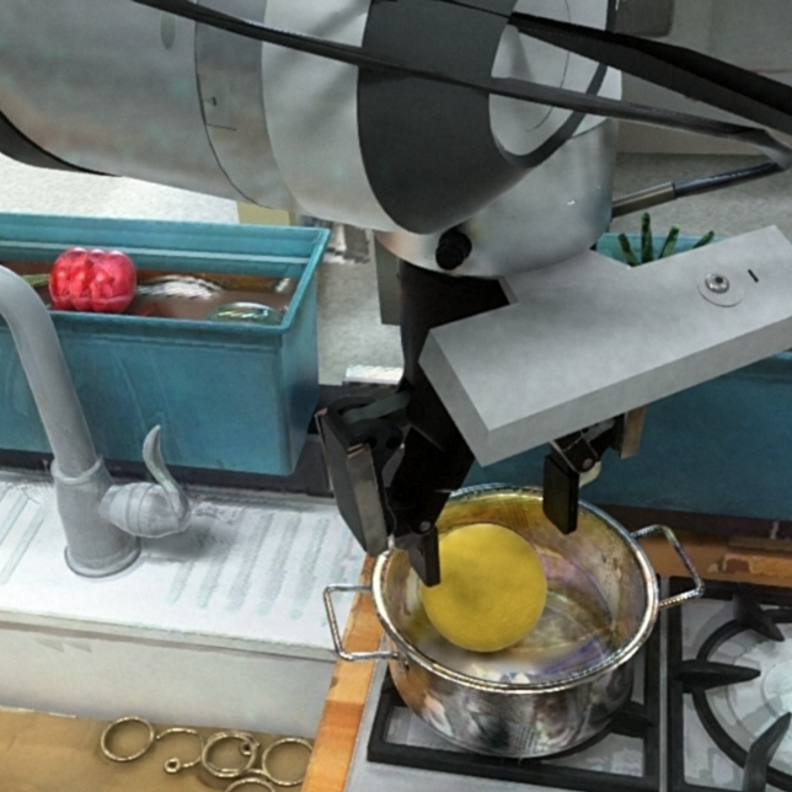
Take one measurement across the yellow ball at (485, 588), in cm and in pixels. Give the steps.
True size ~ 6.1 cm
Edges: (459, 645), (512, 531)
Apparent size = sqrt((512 - 459)**2 + (645 - 531)**2) = 126 px
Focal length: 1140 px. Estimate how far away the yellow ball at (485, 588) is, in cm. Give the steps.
Distance from the camera = focal length * true size / apparent size = 1140 * 6.1 / 126 = 55.2 cm
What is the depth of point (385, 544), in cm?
47.5
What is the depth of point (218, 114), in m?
0.275
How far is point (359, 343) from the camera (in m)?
1.829
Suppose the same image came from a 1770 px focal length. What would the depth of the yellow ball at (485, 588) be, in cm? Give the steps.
Distance from the camera = focal length * true size / apparent size = 1770 * 6.1 / 126 = 85.7 cm
